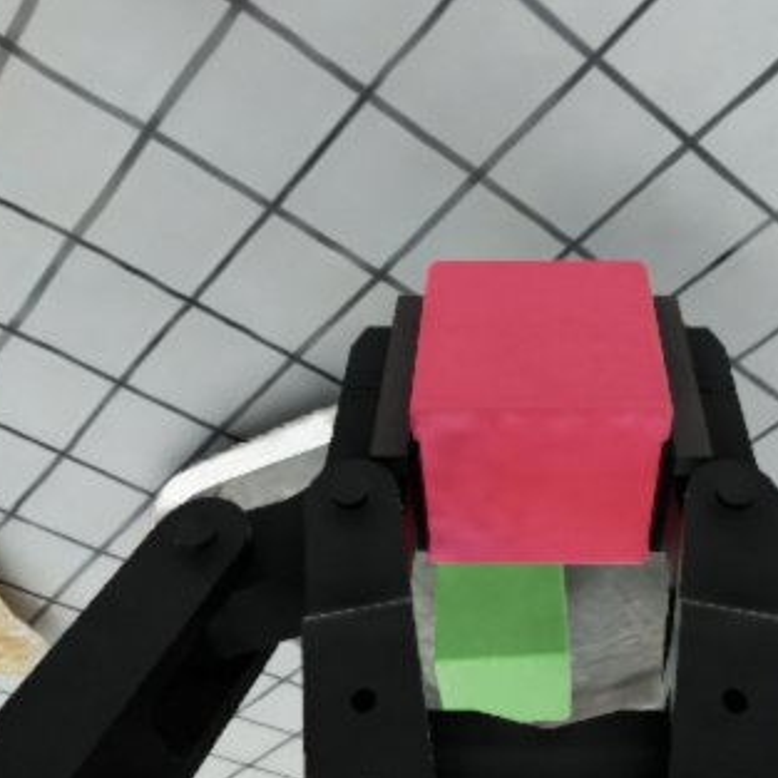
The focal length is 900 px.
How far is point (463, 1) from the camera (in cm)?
22.4
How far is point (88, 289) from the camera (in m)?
0.28
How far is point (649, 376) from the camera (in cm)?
12.5
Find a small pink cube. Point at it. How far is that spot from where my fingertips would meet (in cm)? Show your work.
Where the fingertips would meet: at (537, 359), depth ≈ 15.3 cm
Small pink cube: at (538, 443), depth ≈ 12.4 cm
Ahead = object depth - fingertip depth = 12.4 - 15.3 = -2.9 cm
Right of the fingertips ≈ 0.0 cm
Down from the fingertips ≈ 1.0 cm
Total distance = sqrt(ahead^2 + right^2 + down^2) = sqrt((-2.9)^2 + 0.0^2 + 1.0^2) = 3.1 cm
